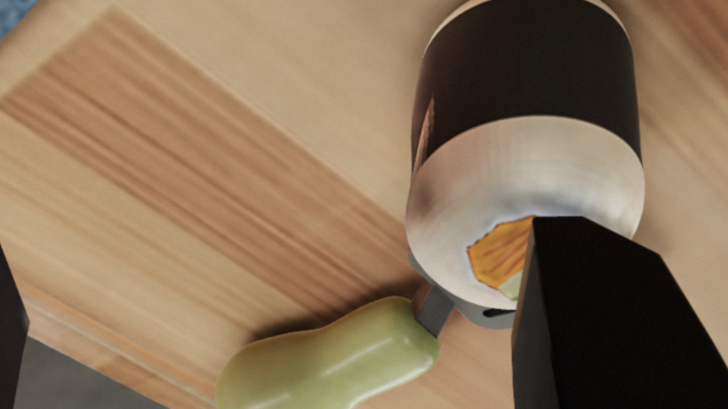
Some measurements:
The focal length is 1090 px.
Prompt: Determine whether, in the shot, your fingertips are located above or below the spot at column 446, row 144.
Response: In the shot, the fingertips are below the spot at column 446, row 144.

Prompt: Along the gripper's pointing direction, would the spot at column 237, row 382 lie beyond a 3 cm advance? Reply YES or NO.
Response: YES

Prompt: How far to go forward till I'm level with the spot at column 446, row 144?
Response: Approx. 34 mm.

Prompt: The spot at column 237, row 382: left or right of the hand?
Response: The spot at column 237, row 382? left.

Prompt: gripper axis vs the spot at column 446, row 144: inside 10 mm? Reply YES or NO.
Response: NO

